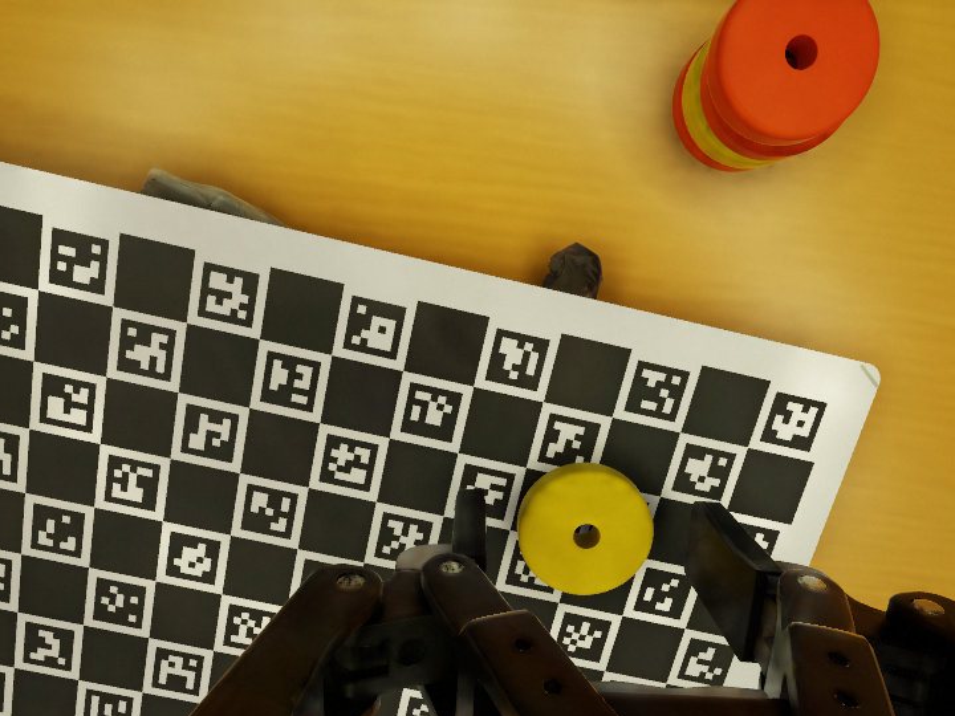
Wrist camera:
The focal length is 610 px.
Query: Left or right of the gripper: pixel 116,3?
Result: For pixel 116,3, it's left.
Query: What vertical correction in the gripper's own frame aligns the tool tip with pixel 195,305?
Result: For the arm to point straight at pixel 195,305, its up/down shift in the gripper frame is 5.8 cm up.
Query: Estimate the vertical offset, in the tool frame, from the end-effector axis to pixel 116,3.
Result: The TCP, moving up or down in the gripper's own frame to center on pixel 116,3, needs to go 14.0 cm up.
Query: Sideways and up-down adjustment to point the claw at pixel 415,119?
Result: The offset is 4.7 cm left and 10.9 cm up.
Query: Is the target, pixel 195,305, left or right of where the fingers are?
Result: Left for pixel 195,305.
